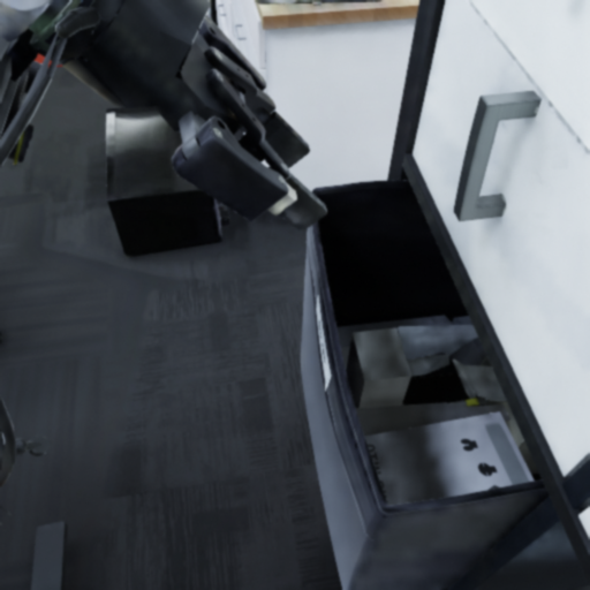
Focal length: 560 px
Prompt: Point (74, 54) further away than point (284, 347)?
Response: No

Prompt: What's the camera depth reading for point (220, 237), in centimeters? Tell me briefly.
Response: Estimated at 217 cm.

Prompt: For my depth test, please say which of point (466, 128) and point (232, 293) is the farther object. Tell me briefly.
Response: I'd go with point (232, 293).

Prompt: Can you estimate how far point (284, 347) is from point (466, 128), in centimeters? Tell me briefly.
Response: It comes to 151 cm.

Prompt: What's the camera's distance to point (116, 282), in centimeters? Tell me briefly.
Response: About 206 cm from the camera.

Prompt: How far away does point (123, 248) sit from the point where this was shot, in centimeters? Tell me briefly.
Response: Approximately 209 cm.

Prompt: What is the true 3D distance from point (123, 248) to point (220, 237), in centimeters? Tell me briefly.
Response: Close to 36 cm.

